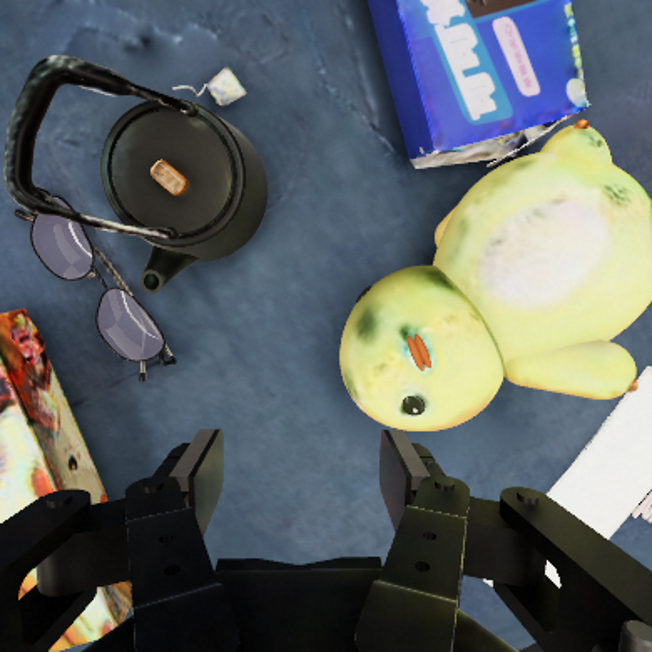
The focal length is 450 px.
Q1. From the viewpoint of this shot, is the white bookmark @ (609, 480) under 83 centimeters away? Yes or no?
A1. yes

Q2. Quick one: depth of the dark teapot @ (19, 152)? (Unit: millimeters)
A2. 226 millimeters or so.

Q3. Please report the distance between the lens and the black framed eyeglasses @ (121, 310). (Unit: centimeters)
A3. Estimated at 29.8 centimeters.

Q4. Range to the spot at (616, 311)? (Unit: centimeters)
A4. Approximately 23.2 centimeters.

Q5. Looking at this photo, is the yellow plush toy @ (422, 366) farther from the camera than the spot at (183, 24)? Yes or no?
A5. no

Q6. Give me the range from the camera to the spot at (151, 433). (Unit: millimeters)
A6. Somewhere near 330 millimeters.

